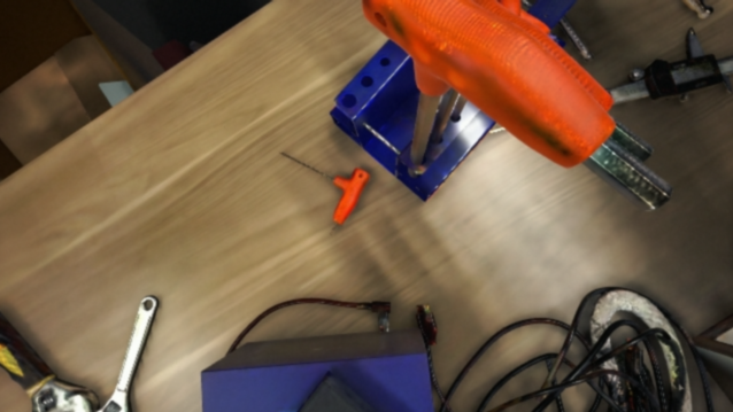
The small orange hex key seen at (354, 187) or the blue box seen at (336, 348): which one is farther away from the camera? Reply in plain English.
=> That's the small orange hex key.
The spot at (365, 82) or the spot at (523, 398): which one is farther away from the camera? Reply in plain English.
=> That's the spot at (365, 82).
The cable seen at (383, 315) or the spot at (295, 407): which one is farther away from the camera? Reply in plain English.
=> That's the cable seen at (383, 315).
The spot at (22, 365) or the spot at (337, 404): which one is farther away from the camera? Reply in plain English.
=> That's the spot at (22, 365).
